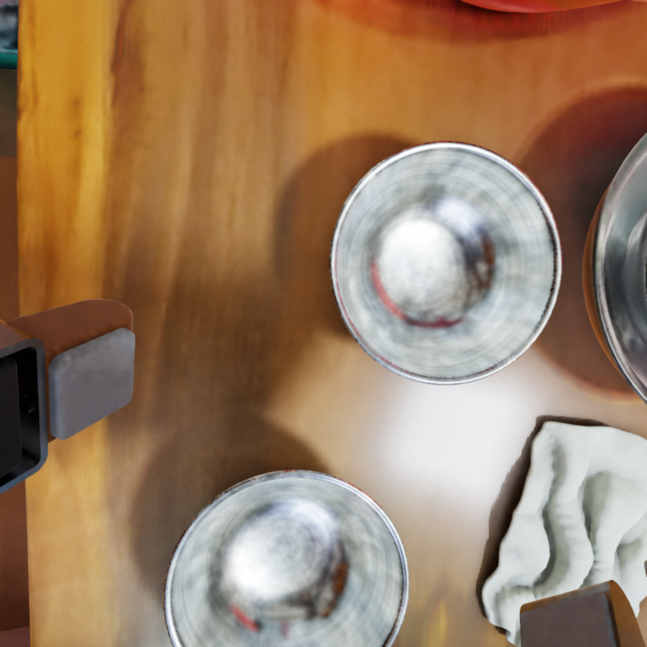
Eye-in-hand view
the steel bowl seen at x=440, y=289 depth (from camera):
12.9 inches
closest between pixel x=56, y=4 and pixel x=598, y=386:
pixel x=56, y=4
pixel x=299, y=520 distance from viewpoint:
12.6 inches
